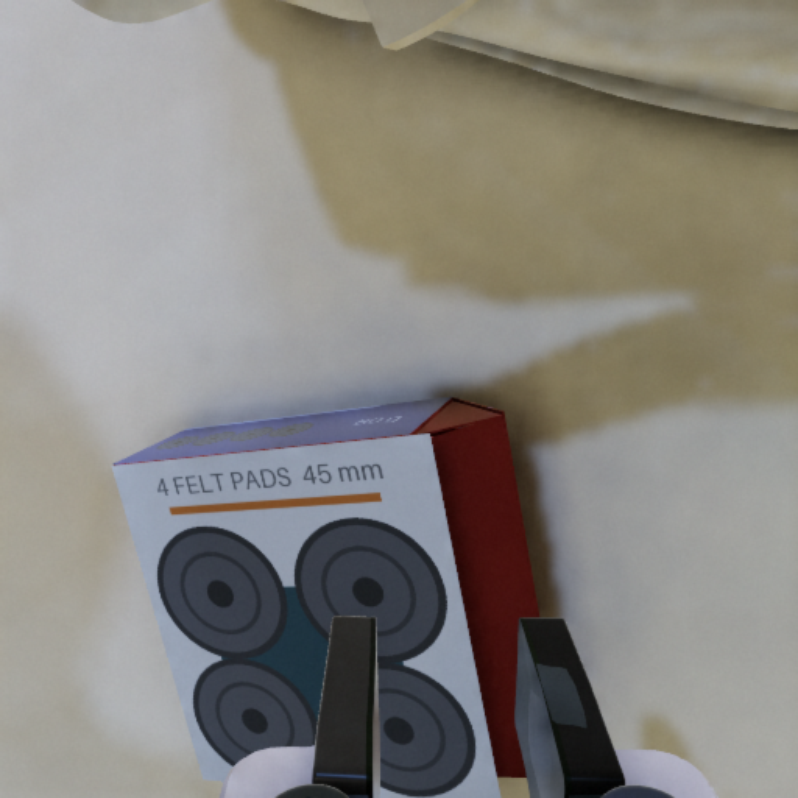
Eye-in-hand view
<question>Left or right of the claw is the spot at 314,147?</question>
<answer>left</answer>
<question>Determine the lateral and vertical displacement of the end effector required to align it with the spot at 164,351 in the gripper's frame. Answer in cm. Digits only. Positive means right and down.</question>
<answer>[-9.4, -2.4]</answer>
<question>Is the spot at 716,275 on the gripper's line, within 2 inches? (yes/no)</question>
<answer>no</answer>
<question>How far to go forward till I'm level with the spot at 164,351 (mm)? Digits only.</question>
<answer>156</answer>
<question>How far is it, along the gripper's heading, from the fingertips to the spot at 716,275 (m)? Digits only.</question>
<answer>0.091</answer>
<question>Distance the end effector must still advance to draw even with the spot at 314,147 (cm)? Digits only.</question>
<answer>13.3</answer>
